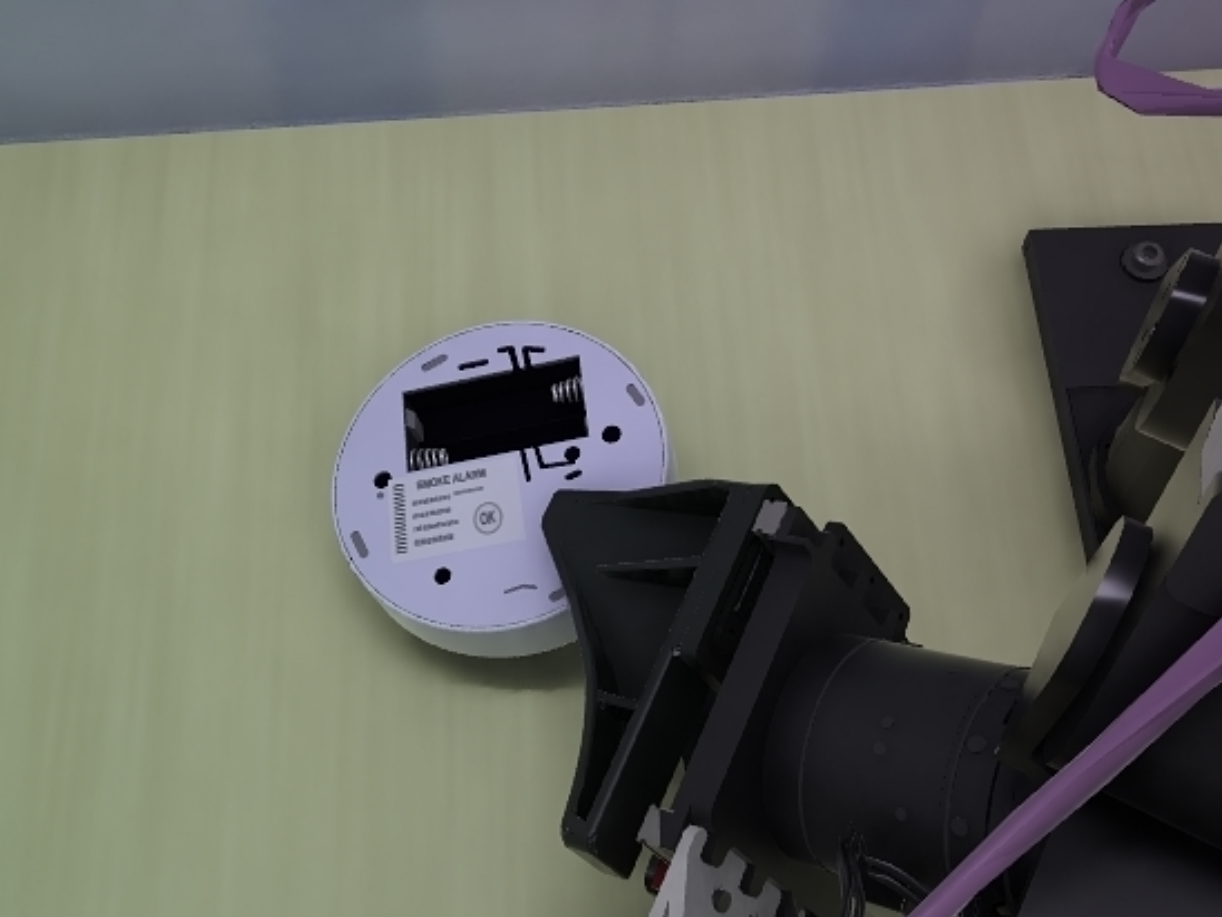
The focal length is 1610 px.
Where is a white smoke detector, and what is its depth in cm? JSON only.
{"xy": [580, 413], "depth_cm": 49.5}
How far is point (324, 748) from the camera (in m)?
0.49
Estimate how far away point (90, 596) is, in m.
0.52
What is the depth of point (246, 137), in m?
0.60
